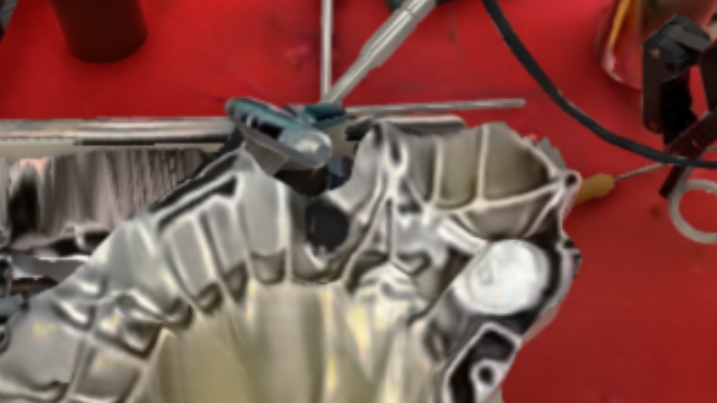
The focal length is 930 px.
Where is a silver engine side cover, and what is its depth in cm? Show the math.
Position in the image: (189, 350)
Edges: (9, 319), (552, 319)
Size in pixels = 552 - 9 = 543 px
Physical size ≈ 24.9 cm
Distance = focal length · physical size / size in pixels = 930 · 24.9 / 543 = 42.6 cm
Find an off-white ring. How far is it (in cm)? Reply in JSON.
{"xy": [691, 186], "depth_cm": 52.6}
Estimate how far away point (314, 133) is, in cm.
47.3
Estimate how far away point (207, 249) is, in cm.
45.5
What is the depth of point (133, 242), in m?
0.451
